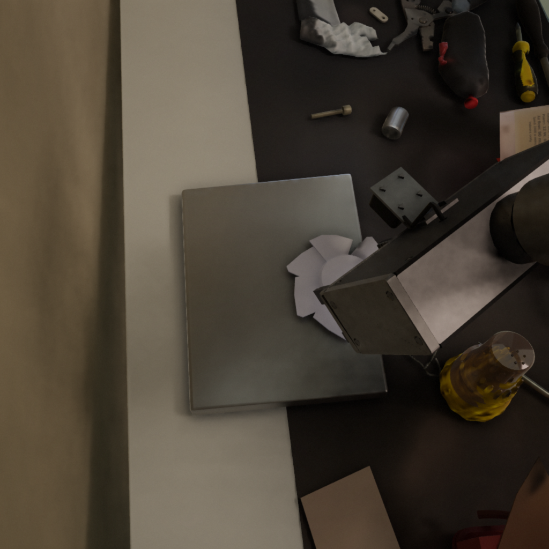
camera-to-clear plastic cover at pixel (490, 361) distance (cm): 42.0
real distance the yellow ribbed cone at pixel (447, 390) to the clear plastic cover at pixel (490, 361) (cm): 6.7
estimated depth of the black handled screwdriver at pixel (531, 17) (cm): 67.7
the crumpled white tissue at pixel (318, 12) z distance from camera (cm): 67.6
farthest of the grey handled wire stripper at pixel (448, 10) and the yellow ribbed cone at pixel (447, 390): grey handled wire stripper
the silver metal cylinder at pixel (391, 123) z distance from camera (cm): 59.2
